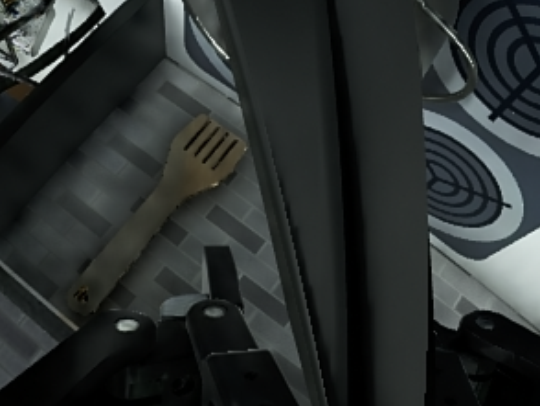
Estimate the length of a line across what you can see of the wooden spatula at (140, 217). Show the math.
Real size: about 15.7 cm
Endpoints: (68, 291), (227, 130)
Size in pixels = sqrt((227 - 68)^2 + (291 - 130)^2) = 226 px
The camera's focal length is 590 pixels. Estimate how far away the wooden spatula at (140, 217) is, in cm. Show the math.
Depth = focal length * real size / size in pixels = 590 * 15.7 / 226 = 41.0 cm
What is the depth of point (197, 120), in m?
0.415
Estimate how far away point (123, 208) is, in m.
0.411
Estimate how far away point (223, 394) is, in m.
0.091
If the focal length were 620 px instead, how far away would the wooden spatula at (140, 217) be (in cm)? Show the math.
Depth = focal length * real size / size in pixels = 620 * 15.7 / 226 = 43.1 cm
